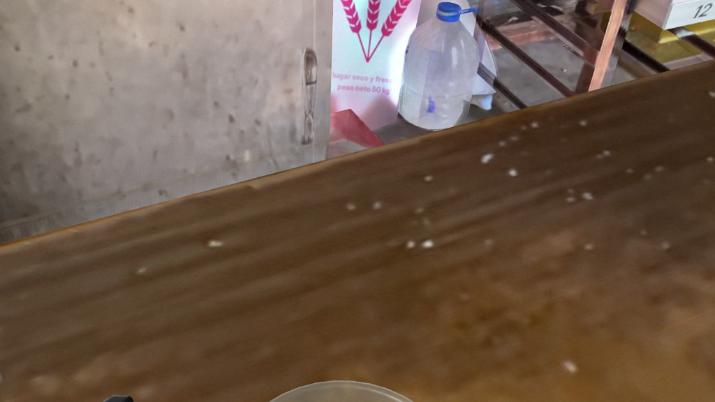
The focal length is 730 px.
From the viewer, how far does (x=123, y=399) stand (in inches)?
4.11

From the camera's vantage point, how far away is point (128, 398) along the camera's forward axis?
106mm
